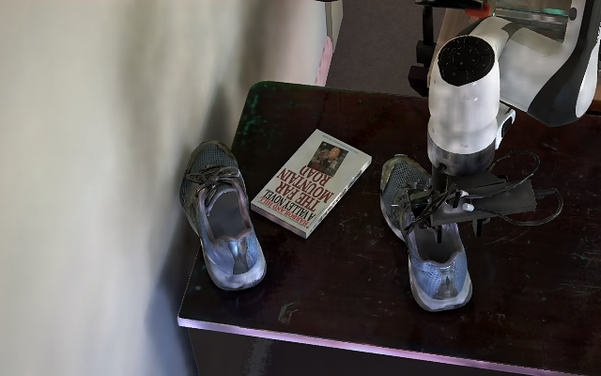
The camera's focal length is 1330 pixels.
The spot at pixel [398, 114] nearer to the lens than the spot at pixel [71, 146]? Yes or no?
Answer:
No
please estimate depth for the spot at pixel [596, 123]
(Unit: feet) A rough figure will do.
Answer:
7 feet
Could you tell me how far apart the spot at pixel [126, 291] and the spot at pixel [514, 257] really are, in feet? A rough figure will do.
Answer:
2 feet
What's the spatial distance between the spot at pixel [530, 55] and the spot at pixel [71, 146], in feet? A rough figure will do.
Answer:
2 feet
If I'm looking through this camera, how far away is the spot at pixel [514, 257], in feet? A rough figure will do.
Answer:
6 feet
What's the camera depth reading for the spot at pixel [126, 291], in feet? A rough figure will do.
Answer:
6 feet
